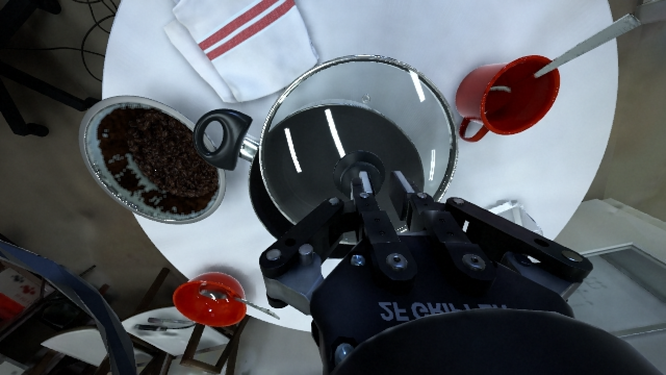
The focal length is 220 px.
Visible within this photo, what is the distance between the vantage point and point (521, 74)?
0.29m

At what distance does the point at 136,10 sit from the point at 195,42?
80 millimetres

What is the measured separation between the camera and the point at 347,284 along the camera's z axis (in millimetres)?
75

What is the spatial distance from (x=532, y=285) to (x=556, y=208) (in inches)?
20.88

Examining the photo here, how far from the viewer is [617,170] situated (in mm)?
1192

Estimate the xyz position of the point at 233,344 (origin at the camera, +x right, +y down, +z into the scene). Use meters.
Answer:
(-0.563, 0.887, 1.218)

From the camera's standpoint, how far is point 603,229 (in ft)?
3.60

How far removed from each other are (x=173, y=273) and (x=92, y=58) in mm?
1354

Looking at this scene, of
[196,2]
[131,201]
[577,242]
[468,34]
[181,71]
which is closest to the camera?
[196,2]

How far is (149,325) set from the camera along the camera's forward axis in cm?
114.8

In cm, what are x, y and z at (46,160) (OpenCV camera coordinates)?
(-155.8, -14.4, 116.9)

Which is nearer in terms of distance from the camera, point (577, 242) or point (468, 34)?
point (468, 34)

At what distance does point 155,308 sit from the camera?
1094 millimetres

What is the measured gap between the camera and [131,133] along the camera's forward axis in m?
0.33

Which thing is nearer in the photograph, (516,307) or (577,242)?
(516,307)

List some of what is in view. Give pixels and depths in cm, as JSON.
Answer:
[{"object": "red bowl", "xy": [205, 314], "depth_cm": 53.9}, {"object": "metal bowl", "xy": [105, 138], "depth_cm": 31.5}, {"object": "chair", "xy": [85, 339], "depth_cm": 121.4}, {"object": "red mug", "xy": [529, 104], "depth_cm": 29.5}]

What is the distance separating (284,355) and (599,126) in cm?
165.1

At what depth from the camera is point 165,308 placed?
3.541 feet
